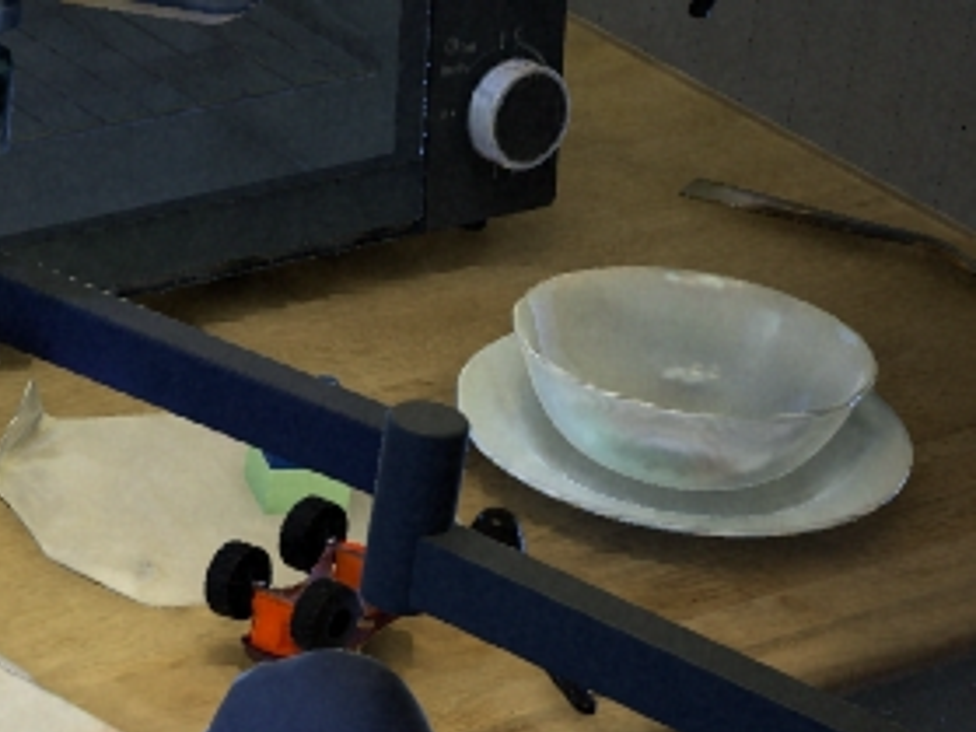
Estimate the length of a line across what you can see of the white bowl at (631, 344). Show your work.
Real size ≈ 12.4 cm
Edge pixels: (521, 352), (852, 407)
Apparent size = √((852 - 521)² + (407 - 352)²) = 336 px
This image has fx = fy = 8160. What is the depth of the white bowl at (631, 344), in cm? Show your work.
Distance = focal length · real size / apparent size = 8160 · 12.4 / 336 = 301.1 cm
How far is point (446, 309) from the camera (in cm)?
317.4
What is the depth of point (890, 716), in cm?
305.1
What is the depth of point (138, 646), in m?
2.893
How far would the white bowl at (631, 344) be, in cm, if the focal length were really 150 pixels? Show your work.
Distance = focal length · real size / apparent size = 150 · 12.4 / 336 = 5.5 cm
